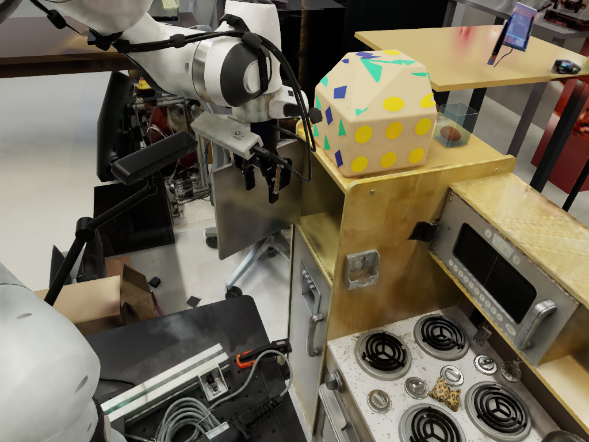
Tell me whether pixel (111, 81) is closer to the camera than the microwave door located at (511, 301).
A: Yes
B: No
B: No
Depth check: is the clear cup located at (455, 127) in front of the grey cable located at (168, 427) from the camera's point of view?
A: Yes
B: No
B: No
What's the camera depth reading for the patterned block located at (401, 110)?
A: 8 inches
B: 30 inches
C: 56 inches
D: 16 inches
B: 30 inches
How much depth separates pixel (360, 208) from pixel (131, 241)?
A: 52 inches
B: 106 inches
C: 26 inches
A: 52 inches
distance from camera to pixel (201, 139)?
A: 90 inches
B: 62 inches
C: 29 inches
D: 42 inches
A: 90 inches
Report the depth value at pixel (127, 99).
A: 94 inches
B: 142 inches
A: 94 inches
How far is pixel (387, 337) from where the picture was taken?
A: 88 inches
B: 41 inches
B: 41 inches
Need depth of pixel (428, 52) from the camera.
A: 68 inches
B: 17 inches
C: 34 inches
A: 68 inches
